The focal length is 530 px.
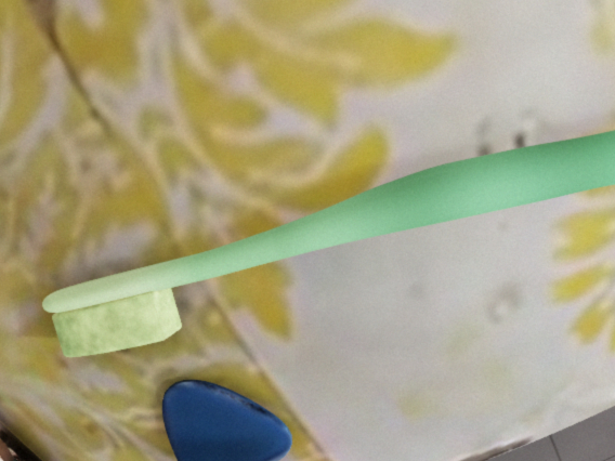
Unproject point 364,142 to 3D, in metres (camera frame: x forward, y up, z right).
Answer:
(0.092, 0.016, 0.010)

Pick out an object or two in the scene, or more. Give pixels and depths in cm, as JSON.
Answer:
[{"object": "green toothbrush", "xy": [566, 169], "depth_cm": 7.8}, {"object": "blue pick", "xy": [243, 427], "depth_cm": 11.8}]

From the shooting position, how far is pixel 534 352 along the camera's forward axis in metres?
0.105

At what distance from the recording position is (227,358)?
11.3 cm

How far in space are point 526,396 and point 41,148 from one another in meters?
0.118

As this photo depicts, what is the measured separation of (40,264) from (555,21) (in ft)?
0.377

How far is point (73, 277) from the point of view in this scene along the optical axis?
0.109 m

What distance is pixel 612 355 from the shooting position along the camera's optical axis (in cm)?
10.4

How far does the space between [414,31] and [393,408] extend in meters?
0.080

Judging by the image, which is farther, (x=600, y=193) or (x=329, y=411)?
(x=329, y=411)

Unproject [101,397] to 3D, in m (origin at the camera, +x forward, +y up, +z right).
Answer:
(0.122, -0.041, -0.052)

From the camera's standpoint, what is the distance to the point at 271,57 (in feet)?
0.290

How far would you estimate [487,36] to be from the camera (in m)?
0.083

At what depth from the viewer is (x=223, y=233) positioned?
102mm

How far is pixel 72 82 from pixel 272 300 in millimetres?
59

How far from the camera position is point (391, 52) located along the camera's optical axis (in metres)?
0.086
